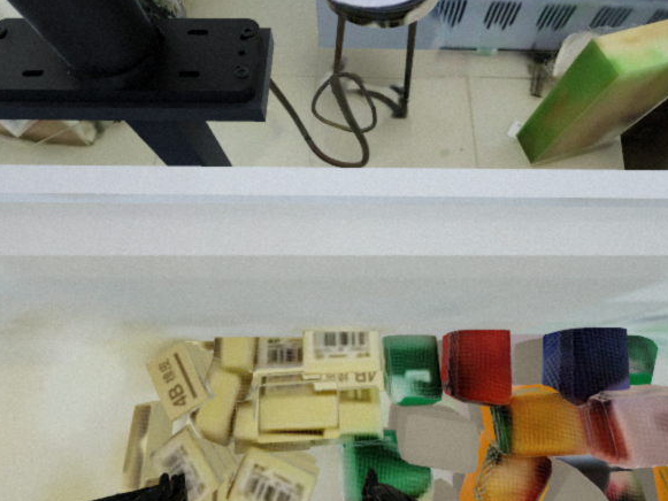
Which of the spot at (429, 386) and the carton at pixel (604, 82) is at the greater distance from the camera? Answer in a sentence.
Seen from the camera, of the spot at (429, 386) and the carton at pixel (604, 82) the further one is the carton at pixel (604, 82).
What depth does the camera see the spot at (44, 218) at? Answer in a sentence.
The camera is separated from the spot at (44, 218) by 0.066 m.
What depth would a depth sensor at the camera report for the spot at (2, 232)? Answer in a sentence.
The camera sees the spot at (2, 232) at a depth of 0.065 m.
The pale yellow box at pixel (294, 414) and the spot at (330, 298): which is further from the camera? Answer in a sentence.
Comparing how far the pale yellow box at pixel (294, 414) and the spot at (330, 298) are from the camera, the farther is the pale yellow box at pixel (294, 414).
How far back from the lens is the spot at (286, 106)? Answer in a sentence.
The distance between the lens and the spot at (286, 106) is 1.031 m.
The spot at (328, 360) and the spot at (137, 10): how much farther off is the second one? Answer in a sentence.
From the viewpoint, the spot at (137, 10) is farther than the spot at (328, 360) by approximately 0.085 m.
